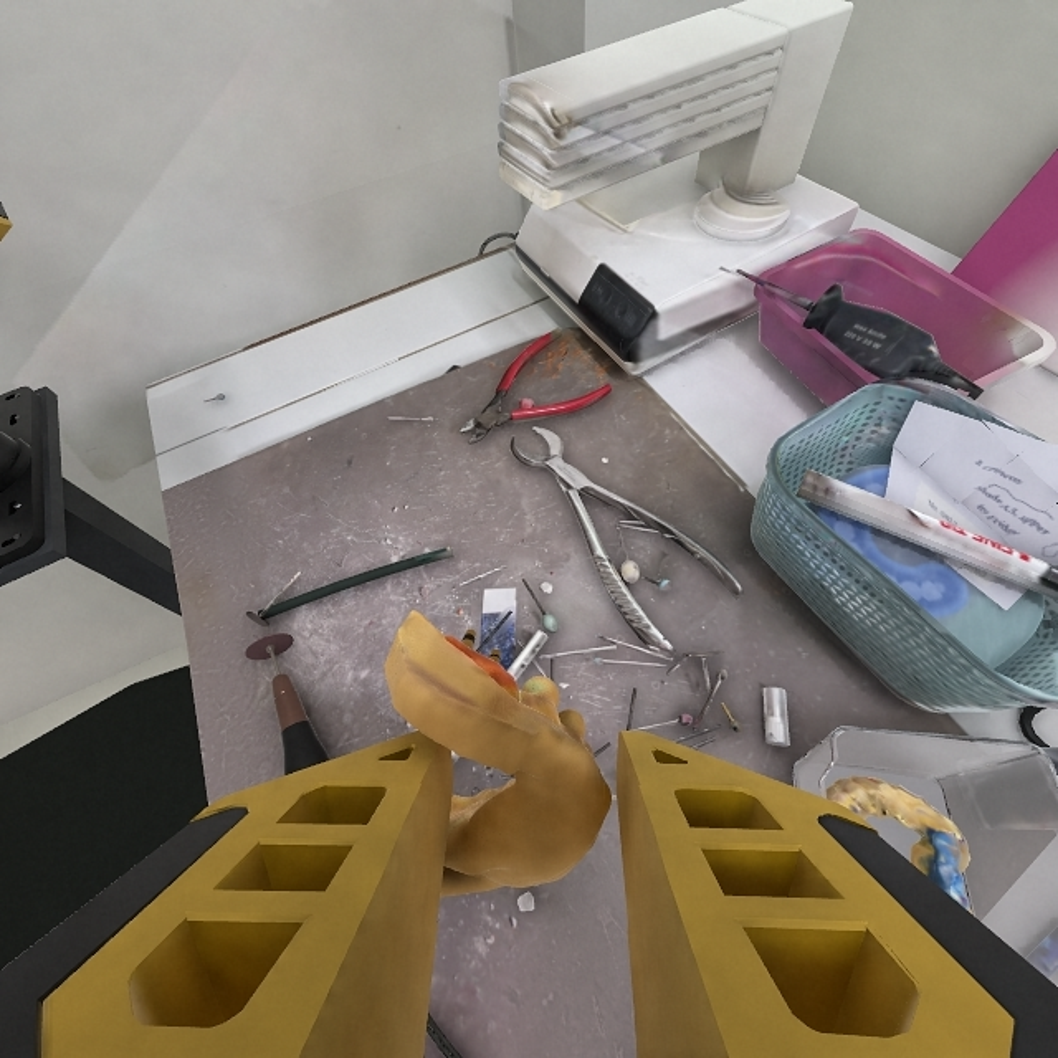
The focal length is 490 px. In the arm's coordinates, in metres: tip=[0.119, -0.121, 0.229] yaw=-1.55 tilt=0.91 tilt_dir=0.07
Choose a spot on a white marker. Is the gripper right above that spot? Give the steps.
White marker: at (982, 549)
Going straight down, the gripper lands at: (563, 796)
Gap right in the picture ≈ 0.219 m
Gap up in the picture ≈ 0.114 m
Picture right, in the arm's axes = (cos(yaw), sin(yaw)) = (cos(-1.55), sin(-1.55)) = (0.021, -1.000)
Picture up, in the arm's axes = (-sin(yaw), cos(yaw)) = (1.000, 0.021)
Move = gap right × picture right + gap up × picture up = 0.219 × (0.021, -1.000) + 0.114 × (1.000, 0.021) = (0.119, -0.217) m
Goal = tip + move = (0.119, -0.121) + (0.119, -0.217) = (0.238, -0.338) m
Distance to move = √(0.119² + (-0.217)²) = 0.247 m
Lined up (within 0.02 m)? 0.247 ≥ 0.02, so no
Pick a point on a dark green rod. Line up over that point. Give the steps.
Dark green rod: at (321, 592)
Going straight down, the gripper lands at: (563, 796)
Gap right in the picture ≈ -0.162 m
Gap up in the picture ≈ 0.118 m
Picture right, in the arm's axes = (cos(yaw), sin(yaw)) = (cos(-1.55), sin(-1.55)) = (0.021, -1.000)
Picture up, in the arm's axes = (-sin(yaw), cos(yaw)) = (1.000, 0.021)
Move = gap right × picture right + gap up × picture up = -0.162 × (0.021, -1.000) + 0.118 × (1.000, 0.021) = (0.115, 0.164) m
Goal = tip + move = (0.119, -0.121) + (0.115, 0.164) = (0.234, 0.043) m
Distance to move = √(0.115² + 0.164²) = 0.200 m
Lined up already (within 0.02 m)? 0.200 ≥ 0.02, so no
